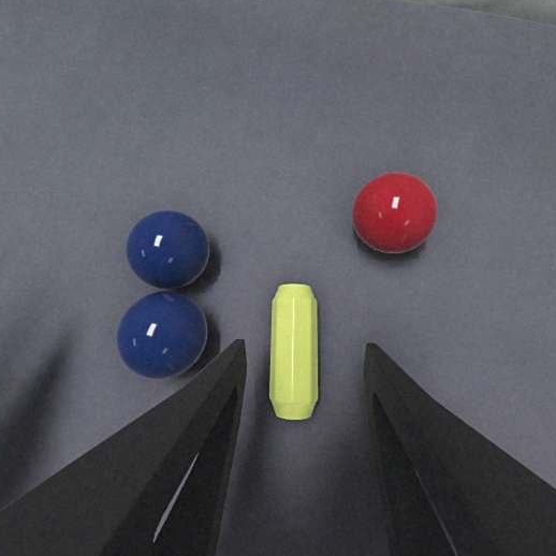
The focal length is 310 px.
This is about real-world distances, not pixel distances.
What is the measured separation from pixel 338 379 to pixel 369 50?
7.07 inches

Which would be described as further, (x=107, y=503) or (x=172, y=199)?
(x=172, y=199)

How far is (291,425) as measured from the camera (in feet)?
0.446

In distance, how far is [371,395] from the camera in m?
0.095

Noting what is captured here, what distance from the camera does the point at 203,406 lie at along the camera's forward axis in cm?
6.9

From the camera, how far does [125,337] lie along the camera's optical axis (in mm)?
116

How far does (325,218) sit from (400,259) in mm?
40

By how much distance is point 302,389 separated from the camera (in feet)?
0.397

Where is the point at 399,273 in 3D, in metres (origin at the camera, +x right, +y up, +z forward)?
(0.057, 0.003, 0.144)

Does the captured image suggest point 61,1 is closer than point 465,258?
No

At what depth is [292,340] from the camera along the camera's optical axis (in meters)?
0.124

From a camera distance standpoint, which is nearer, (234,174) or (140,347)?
(140,347)

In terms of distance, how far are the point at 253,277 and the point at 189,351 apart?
4.6cm

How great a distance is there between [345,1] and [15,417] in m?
0.283

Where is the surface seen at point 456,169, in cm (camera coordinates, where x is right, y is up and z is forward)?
(9.0, 5.5, 15.1)

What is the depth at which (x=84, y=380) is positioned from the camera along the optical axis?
0.484ft

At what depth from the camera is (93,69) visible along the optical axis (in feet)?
0.604
